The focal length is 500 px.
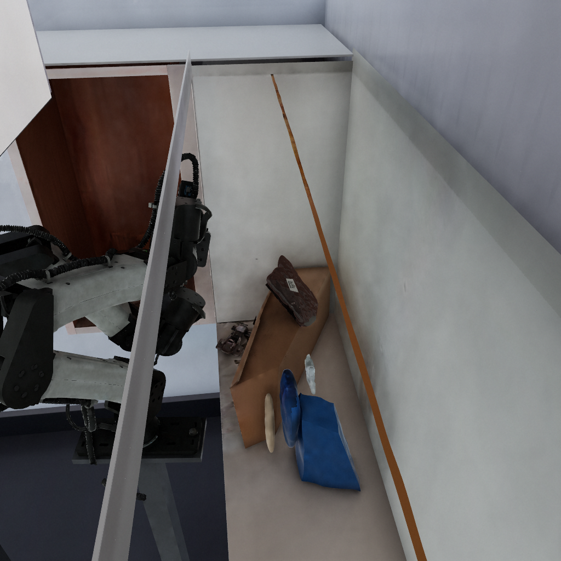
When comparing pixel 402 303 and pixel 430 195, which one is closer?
pixel 430 195

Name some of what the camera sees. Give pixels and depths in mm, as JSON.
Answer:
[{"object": "blue bag", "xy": [318, 427], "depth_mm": 740}, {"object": "beige elongated teardrop", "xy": [268, 416], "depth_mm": 842}, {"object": "dark reddish-brown slab", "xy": [284, 281], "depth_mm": 963}]

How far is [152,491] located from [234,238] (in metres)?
0.509

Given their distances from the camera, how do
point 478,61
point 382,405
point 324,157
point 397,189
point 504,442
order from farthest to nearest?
point 324,157
point 382,405
point 397,189
point 478,61
point 504,442

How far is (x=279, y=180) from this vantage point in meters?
0.986

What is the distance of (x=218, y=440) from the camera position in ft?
5.641

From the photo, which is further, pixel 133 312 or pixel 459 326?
pixel 133 312

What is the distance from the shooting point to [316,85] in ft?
2.920

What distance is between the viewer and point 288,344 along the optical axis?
90.6 centimetres

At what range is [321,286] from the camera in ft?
3.478

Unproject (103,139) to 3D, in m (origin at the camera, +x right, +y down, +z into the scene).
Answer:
(-0.423, -0.337, 1.201)

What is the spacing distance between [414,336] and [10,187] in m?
1.087

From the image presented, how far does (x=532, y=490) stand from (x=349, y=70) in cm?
72.6

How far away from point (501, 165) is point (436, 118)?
0.504ft

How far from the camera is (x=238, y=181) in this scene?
97.6cm

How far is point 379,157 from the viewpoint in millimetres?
751

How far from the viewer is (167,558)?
1053 mm

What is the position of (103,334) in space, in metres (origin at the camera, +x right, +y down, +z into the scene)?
(-0.547, 0.167, 1.556)
